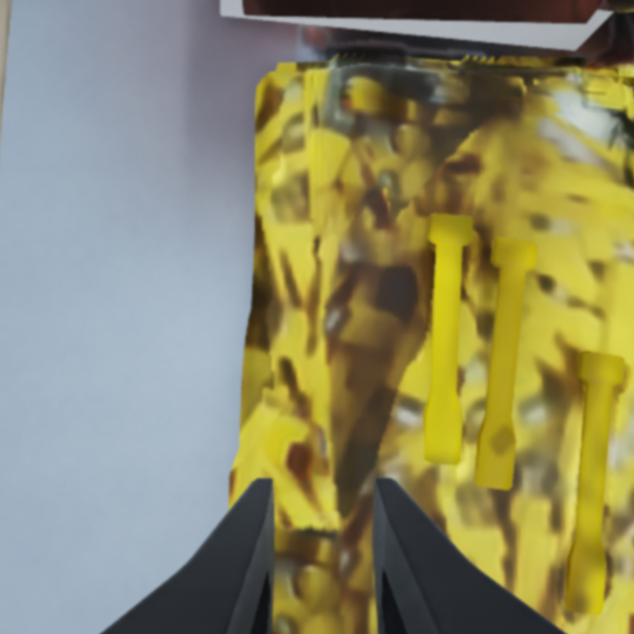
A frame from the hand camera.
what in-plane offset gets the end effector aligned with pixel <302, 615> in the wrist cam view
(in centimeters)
Left 0.4 centimetres / down 5.3 centimetres
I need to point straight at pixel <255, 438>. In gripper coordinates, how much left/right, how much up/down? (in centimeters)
Left 1.6 centimetres / down 2.4 centimetres
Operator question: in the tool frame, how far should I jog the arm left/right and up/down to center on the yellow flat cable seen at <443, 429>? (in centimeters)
Right 2.9 centimetres / down 1.4 centimetres
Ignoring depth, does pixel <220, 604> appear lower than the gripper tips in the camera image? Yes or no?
Yes
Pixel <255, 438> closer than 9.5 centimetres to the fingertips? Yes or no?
Yes
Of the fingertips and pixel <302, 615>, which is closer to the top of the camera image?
The fingertips
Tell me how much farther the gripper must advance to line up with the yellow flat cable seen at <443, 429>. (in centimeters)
4.3 centimetres
